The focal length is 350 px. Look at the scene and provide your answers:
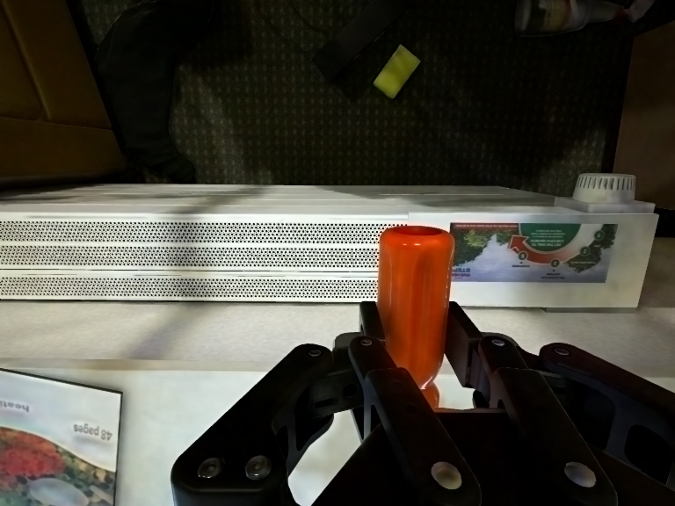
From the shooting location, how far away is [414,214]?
0.428 metres

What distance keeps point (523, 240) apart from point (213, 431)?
1.446ft

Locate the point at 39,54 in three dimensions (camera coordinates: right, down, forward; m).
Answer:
(-0.593, -0.396, 0.703)

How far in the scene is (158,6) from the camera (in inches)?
32.42

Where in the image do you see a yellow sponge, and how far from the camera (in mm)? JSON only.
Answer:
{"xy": [390, 74], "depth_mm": 926}

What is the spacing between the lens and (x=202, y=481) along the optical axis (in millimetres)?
70

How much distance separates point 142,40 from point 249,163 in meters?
0.372

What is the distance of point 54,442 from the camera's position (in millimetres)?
312

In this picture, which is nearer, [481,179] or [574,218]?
[574,218]

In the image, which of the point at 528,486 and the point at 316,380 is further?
the point at 316,380

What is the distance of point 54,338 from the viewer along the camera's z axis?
38.3 cm

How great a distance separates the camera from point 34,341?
37.7 cm

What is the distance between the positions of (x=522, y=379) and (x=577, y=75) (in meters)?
1.147

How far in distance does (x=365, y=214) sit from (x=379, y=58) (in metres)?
0.694

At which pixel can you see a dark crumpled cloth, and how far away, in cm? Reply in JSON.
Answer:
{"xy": [146, 55], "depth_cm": 88.0}

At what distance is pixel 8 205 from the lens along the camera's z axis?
492 mm

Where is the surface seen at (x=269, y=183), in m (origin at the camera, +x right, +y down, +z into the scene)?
(-0.198, -0.203, 1.026)

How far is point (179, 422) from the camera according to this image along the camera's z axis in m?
0.310

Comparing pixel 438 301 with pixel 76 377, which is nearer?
pixel 438 301
